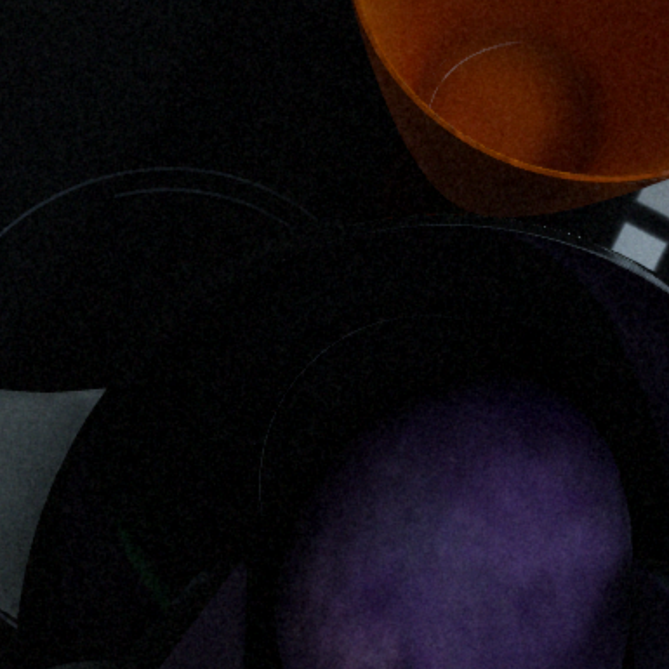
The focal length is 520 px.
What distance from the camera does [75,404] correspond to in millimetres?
85

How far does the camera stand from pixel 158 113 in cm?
16.1

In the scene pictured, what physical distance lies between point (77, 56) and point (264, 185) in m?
0.071

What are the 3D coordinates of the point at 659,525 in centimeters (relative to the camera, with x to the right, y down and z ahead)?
(7.5, 4.3, 11.1)

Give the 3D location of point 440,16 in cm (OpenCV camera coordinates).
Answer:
(2.9, -8.3, 12.4)

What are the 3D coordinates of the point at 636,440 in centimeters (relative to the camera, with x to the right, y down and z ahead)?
(7.3, 2.5, 11.6)

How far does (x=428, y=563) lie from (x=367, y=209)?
0.327 ft

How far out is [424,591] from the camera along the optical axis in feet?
0.283

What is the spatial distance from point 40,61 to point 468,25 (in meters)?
0.130

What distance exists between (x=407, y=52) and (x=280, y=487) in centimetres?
12.1

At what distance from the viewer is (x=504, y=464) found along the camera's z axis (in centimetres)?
9.3

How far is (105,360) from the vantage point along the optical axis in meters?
0.162

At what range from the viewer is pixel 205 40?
159 mm

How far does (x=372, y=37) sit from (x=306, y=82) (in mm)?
89

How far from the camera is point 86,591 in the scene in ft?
0.292

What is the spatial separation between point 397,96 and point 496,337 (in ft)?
0.282

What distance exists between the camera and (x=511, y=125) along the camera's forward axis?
13.7cm

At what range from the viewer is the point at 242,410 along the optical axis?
0.141 m
